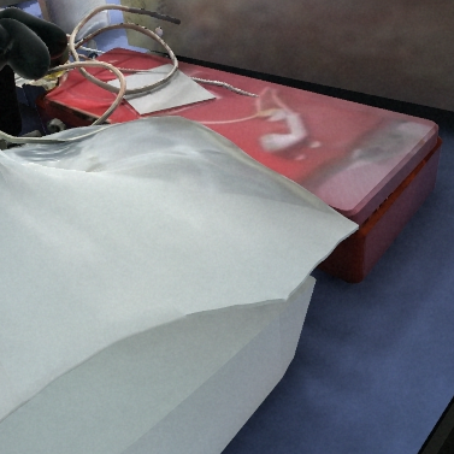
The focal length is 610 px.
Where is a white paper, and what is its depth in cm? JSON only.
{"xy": [176, 92], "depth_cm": 29.8}
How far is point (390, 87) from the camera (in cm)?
30.1
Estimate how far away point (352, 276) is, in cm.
22.9
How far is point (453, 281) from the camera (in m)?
0.225
